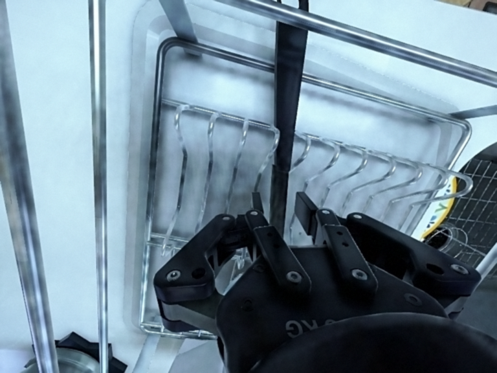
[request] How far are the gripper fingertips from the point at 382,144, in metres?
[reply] 0.135 metres
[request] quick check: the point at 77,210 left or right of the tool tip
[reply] left
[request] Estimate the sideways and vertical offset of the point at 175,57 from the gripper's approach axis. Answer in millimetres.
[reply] 91 millimetres left; 122 millimetres up
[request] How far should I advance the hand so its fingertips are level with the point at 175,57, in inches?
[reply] 1.8 inches
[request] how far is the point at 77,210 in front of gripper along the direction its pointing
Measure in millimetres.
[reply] 44 millimetres
